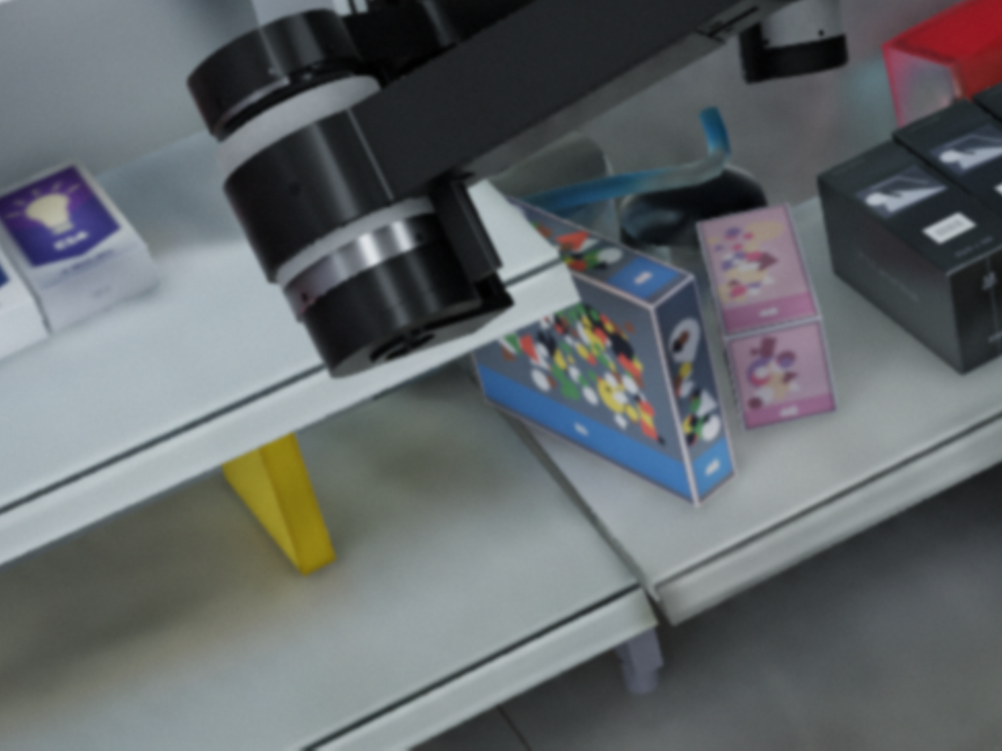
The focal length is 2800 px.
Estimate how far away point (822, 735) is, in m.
2.13
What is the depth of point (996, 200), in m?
2.19
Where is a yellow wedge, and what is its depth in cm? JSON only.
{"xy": [280, 491], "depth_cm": 208.6}
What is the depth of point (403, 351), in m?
1.23
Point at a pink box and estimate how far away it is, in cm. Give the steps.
Position in the image: (791, 358)
Opposite edges: (719, 327), (819, 305)
Size in pixels = sqrt((819 - 719)**2 + (327 - 305)**2) = 102 px
True size ~ 7.8 cm
Distance = focal length * true size / size in pixels = 2800 * 7.8 / 102 = 214.1 cm
